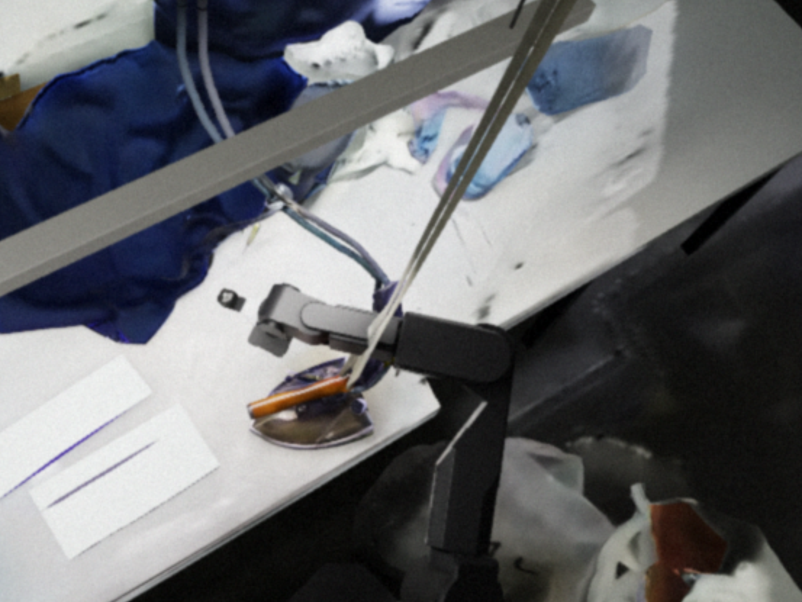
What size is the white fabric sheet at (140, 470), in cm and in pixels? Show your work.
Physical size ≈ 29.7 cm
Opposite edges: (49, 525), (200, 435)
Size in pixels = sqrt((200 - 49)^2 + (525 - 435)^2) = 176 px
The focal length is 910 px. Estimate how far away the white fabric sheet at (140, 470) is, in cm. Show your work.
Distance = focal length * physical size / size in pixels = 910 * 29.7 / 176 = 153.6 cm
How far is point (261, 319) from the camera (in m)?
1.41
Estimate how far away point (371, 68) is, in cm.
186.2
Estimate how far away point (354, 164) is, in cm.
188.2
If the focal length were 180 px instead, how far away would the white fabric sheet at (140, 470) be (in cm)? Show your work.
Distance = focal length * physical size / size in pixels = 180 * 29.7 / 176 = 30.4 cm
